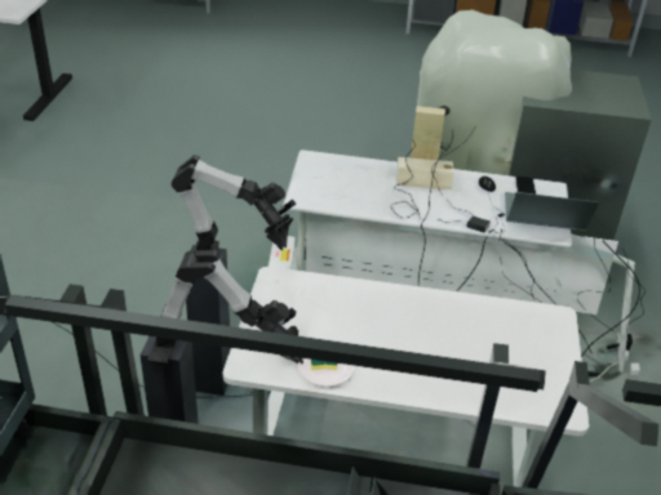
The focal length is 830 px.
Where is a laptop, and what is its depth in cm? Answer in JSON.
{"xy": [569, 210], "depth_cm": 337.4}
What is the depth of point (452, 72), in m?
3.92
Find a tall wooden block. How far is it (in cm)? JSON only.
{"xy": [426, 147], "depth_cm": 372.0}
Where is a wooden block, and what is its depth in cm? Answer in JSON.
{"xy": [420, 164], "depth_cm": 367.8}
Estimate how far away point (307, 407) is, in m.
3.67
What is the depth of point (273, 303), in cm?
275.7
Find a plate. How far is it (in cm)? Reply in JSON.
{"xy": [322, 379], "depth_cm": 278.2}
